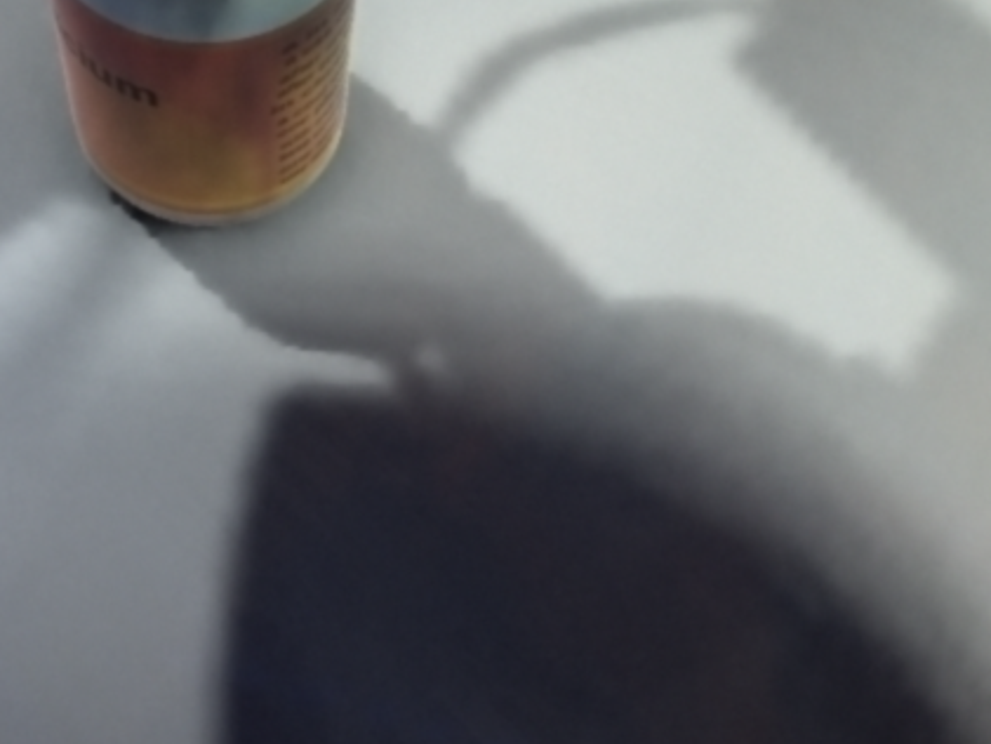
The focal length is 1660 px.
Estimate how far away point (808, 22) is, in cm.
34.6
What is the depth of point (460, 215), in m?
0.316
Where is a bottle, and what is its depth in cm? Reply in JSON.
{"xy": [217, 74], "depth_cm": 25.7}
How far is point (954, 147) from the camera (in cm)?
33.7
